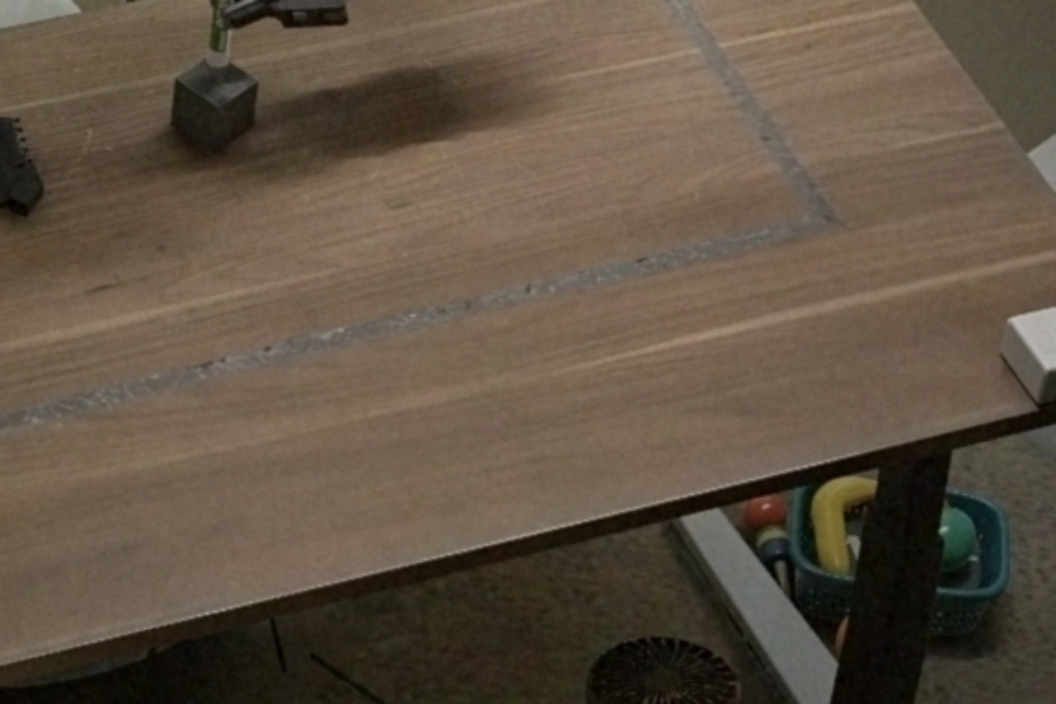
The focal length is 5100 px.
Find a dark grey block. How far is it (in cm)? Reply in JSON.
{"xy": [196, 97], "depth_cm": 448.7}
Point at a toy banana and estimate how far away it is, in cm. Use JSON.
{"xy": [827, 500], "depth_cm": 536.4}
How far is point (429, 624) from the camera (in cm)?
530.6
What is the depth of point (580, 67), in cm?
464.5
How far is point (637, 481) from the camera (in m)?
4.270
